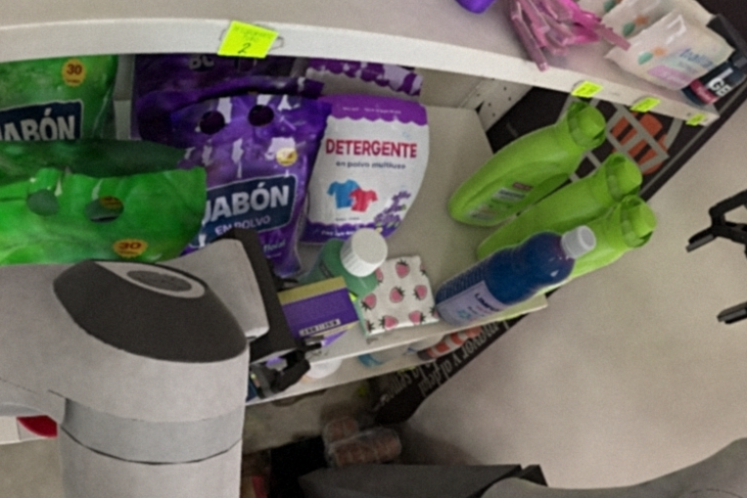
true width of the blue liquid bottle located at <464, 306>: 3 inches
